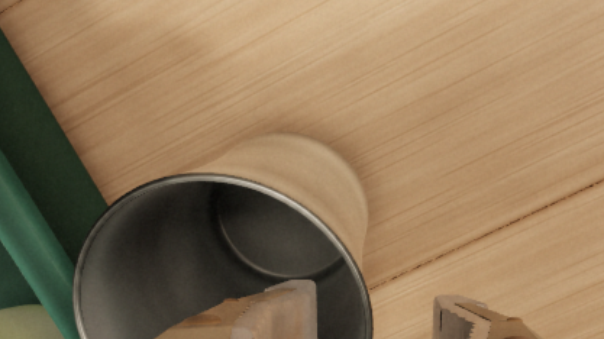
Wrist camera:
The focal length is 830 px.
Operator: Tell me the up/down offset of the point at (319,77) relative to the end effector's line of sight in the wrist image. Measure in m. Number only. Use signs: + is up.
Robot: 0.051
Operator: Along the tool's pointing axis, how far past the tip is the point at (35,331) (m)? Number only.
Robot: 0.063
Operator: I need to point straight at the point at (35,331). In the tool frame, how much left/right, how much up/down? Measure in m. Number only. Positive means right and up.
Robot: (-0.120, -0.032)
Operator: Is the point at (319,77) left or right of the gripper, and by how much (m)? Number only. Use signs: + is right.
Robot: -0.021
